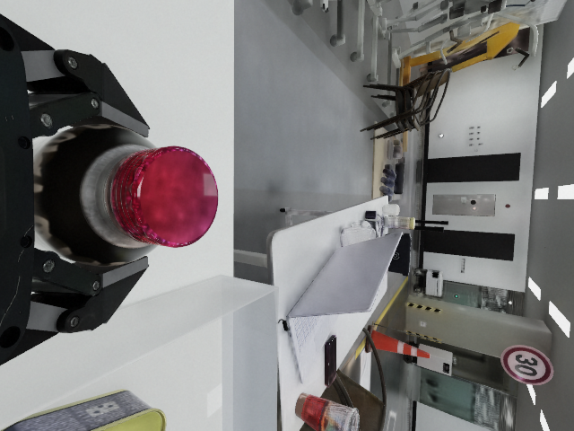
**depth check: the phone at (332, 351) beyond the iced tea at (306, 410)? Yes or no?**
Yes.

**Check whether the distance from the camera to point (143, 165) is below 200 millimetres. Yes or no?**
Yes.

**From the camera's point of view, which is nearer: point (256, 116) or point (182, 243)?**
Point (182, 243) is nearer the lens.

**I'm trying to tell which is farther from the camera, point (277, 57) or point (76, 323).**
Point (277, 57) lies farther out.

